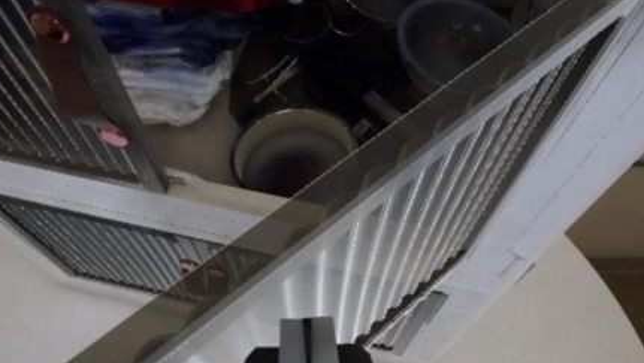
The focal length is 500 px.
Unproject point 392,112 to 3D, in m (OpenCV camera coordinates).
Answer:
(0.051, -0.051, 0.374)

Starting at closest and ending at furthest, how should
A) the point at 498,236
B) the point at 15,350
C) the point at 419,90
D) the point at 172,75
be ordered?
1. the point at 498,236
2. the point at 172,75
3. the point at 419,90
4. the point at 15,350

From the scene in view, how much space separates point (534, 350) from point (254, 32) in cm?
48.5

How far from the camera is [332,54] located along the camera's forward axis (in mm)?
436

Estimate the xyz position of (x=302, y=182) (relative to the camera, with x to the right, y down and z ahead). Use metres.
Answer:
(-0.015, 0.001, 0.367)

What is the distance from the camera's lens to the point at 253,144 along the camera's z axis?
38.7 cm

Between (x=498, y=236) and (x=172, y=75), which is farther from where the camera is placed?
(x=172, y=75)

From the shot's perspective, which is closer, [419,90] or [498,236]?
[498,236]

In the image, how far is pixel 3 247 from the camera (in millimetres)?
644

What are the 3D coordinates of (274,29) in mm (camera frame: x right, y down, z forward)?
(-33, -104, 346)

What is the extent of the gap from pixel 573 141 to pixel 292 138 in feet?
0.756

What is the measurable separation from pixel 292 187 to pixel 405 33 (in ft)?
0.474

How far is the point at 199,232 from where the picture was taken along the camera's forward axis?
0.366 meters

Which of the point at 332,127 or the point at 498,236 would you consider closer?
the point at 498,236

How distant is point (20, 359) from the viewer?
57.0 cm

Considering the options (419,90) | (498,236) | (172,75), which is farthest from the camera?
(419,90)

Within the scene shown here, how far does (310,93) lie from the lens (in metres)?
0.404

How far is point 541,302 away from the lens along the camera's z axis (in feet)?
2.021

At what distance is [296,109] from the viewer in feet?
1.257

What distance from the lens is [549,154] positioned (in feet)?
0.679

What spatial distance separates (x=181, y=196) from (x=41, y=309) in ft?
1.314

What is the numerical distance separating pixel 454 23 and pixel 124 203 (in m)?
0.287

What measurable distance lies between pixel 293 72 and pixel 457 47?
13.4 centimetres
